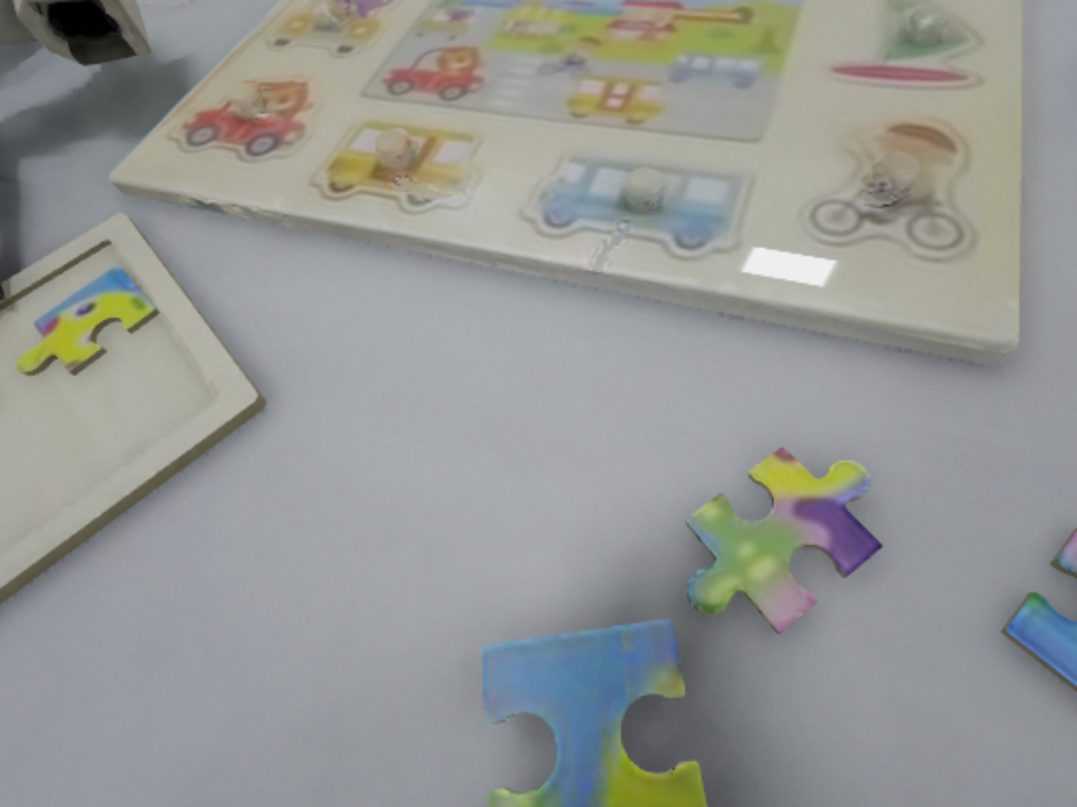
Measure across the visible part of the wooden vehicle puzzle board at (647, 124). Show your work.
Physical size ≈ 28.1 cm
Edges: (165, 114), (1020, 132)
Apparent size = √((1020 - 165)² + (132 - 114)²) = 855 px
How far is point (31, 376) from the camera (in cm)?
17.6
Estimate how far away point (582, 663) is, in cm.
8.8
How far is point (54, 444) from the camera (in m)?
0.163
